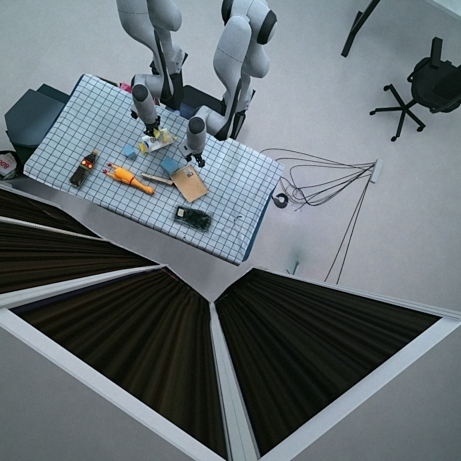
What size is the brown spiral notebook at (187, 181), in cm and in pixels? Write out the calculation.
Physical size ≈ 21.0 cm
Opposite edges: (180, 169), (198, 197)
Apparent size = sqrt((198 - 180)^2 + (197 - 169)^2) = 33 px
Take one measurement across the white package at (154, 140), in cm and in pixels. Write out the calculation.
Physical size ≈ 20.5 cm
Opposite edges: (139, 147), (171, 134)
Apparent size = sqrt((171 - 139)^2 + (147 - 134)^2) = 35 px
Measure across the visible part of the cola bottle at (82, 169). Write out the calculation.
Physical size ≈ 21.5 cm
Opposite edges: (73, 184), (94, 153)
Apparent size = sqrt((94 - 73)^2 + (184 - 153)^2) = 37 px
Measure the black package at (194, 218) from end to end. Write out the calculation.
Physical size ≈ 24.1 cm
Opposite edges: (172, 213), (211, 223)
Apparent size = sqrt((211 - 172)^2 + (223 - 213)^2) = 40 px
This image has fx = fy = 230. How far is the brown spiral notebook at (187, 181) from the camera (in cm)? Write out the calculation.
Depth = focal length * physical size / apparent size = 230 * 21.0 / 33 = 146.4 cm
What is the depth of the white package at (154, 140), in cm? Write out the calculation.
Depth = focal length * physical size / apparent size = 230 * 20.5 / 35 = 134.7 cm
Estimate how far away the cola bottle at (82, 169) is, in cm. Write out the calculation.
Depth = focal length * physical size / apparent size = 230 * 21.5 / 37 = 133.6 cm
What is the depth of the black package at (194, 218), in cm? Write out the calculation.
Depth = focal length * physical size / apparent size = 230 * 24.1 / 40 = 138.6 cm
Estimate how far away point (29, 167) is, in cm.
129.3
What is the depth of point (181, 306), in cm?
106.4
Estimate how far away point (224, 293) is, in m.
1.848
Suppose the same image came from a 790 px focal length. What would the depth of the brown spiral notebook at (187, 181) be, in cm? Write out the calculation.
Depth = focal length * physical size / apparent size = 790 * 21.0 / 33 = 502.7 cm
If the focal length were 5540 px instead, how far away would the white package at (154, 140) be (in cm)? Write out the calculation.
Depth = focal length * physical size / apparent size = 5540 * 20.5 / 35 = 3244.9 cm
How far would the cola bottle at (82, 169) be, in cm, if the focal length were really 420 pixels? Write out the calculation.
Depth = focal length * physical size / apparent size = 420 * 21.5 / 37 = 244.1 cm
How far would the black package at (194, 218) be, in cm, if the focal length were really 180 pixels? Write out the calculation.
Depth = focal length * physical size / apparent size = 180 * 24.1 / 40 = 108.5 cm
